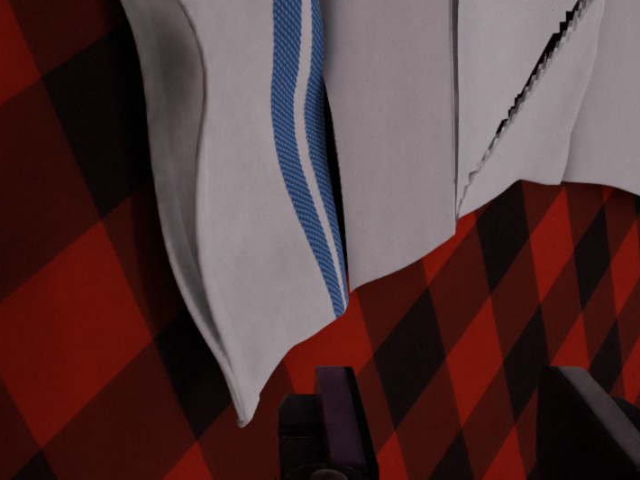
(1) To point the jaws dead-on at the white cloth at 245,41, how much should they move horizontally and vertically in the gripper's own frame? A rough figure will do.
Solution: The gripper should go 4 cm to the left and 6 cm up.
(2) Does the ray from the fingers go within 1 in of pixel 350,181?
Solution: Yes.
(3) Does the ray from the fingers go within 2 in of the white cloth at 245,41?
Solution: No.
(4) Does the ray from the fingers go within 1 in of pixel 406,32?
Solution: No.
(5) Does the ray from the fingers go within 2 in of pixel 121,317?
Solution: No.
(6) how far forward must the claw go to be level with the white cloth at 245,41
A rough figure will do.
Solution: 11 cm more.
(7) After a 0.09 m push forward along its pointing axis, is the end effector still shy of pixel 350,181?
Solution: Yes.
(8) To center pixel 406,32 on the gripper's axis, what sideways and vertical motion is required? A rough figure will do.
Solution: The alignment correction needed for pixel 406,32 in the end effector's frame is 2 cm to the right and 6 cm up.
